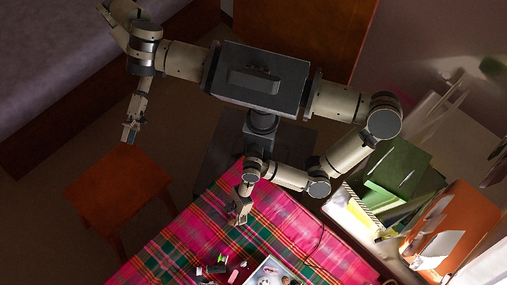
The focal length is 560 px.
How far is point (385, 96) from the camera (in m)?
1.826
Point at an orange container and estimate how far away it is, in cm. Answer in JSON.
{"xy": [406, 253], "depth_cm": 180.2}
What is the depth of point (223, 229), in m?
2.057
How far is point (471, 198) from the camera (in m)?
1.905
